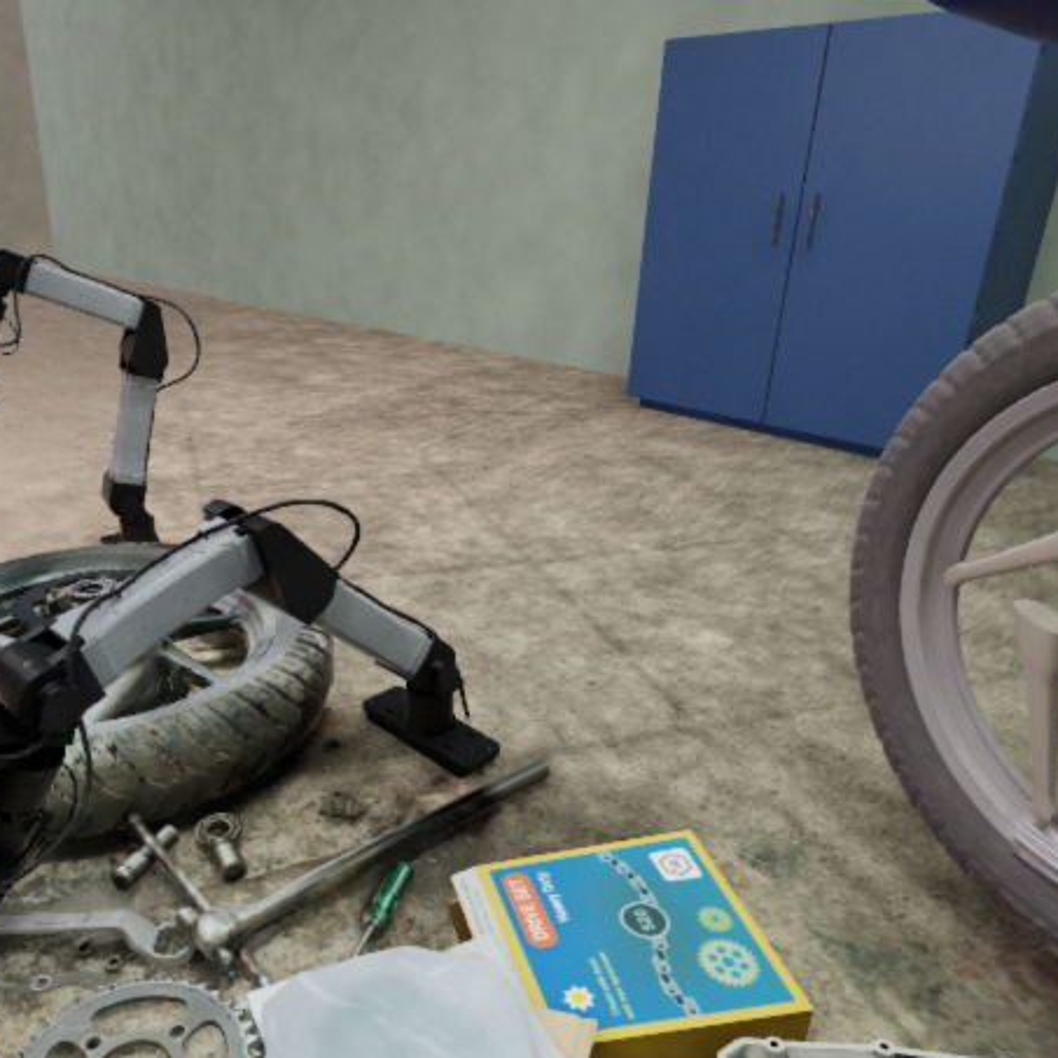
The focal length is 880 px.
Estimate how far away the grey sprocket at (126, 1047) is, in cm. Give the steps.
Actual size ≈ 18.3 cm
Edges: (21, 1047), (249, 1047)
Size in the image = 249 - 21 = 228 px
Depth = focal length · actual size / size in the image = 880 · 18.3 / 228 = 70.6 cm
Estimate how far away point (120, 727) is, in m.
0.939
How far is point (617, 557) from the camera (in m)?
1.759
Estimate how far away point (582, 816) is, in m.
1.020
